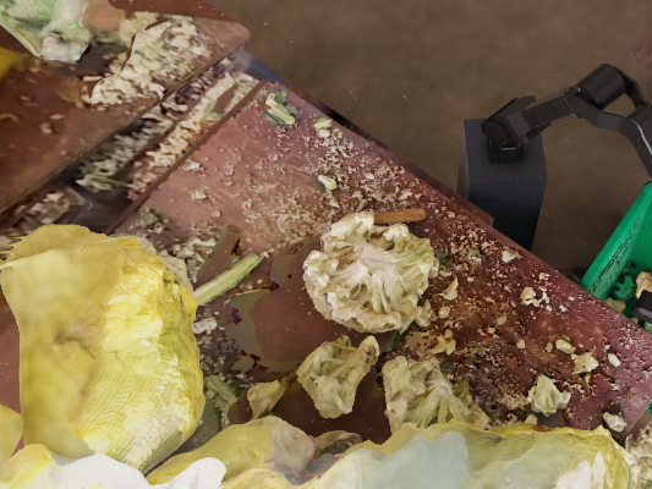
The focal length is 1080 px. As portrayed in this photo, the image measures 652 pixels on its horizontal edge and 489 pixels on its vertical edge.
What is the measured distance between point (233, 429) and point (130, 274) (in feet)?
0.92

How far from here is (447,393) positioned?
169.5cm

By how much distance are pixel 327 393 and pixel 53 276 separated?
458mm

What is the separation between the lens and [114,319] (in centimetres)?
160.6

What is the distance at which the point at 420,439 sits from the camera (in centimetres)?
144.9

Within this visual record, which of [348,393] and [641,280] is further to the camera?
[641,280]

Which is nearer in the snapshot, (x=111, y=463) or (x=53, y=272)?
(x=111, y=463)

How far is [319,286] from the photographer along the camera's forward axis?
1.76m

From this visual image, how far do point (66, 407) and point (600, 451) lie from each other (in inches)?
30.02

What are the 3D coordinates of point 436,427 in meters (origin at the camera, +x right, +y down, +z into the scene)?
(0.157, 0.260, 1.543)

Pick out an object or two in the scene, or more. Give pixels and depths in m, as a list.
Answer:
- green leaf stalk (237,270): 1.906 m
- leaf scrap (285,115): 2.060 m
- small pale floret (543,394): 1.738 m

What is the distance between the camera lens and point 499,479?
4.723ft

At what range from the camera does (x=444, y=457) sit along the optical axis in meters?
1.44

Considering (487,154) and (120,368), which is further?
(487,154)

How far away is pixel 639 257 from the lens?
219.5 cm

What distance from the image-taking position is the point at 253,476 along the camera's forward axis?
149.8cm

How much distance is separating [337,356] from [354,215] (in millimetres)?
244

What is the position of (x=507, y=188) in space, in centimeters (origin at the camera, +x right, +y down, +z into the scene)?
(33.3, -10.2, 199.6)
